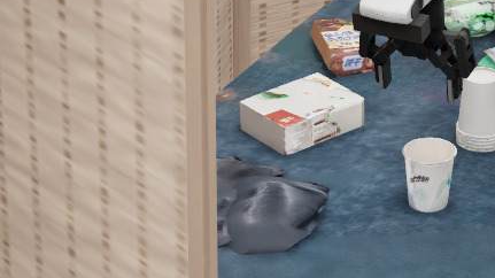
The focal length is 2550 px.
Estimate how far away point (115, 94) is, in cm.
270.8
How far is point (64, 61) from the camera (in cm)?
276.3
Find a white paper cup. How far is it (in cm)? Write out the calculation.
Location: (426, 186)
Edge pixels: (429, 138), (429, 212)
Size in the image = 212 − 138 = 74 px
True size ≈ 10.2 cm
Distance from the camera = focal length × true size ÷ size in the image = 2550 × 10.2 ÷ 74 = 351.5 cm
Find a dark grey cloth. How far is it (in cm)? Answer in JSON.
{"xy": [283, 209], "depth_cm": 342.6}
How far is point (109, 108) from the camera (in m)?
2.73
